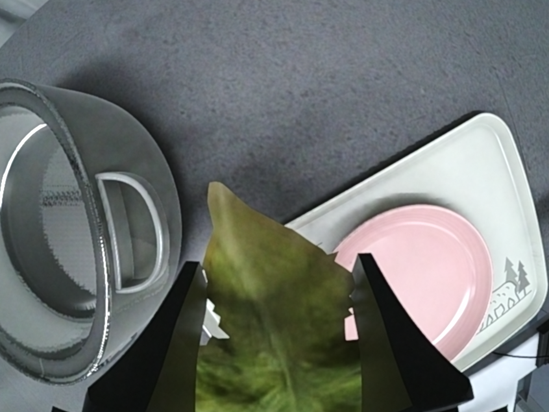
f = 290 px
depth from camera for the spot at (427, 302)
26.1 cm
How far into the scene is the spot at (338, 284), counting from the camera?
11.5 cm
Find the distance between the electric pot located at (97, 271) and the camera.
14.8 cm
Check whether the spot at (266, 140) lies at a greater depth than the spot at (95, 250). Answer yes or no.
yes
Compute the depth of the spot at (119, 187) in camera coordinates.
15.5 cm
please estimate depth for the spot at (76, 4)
24.7 cm
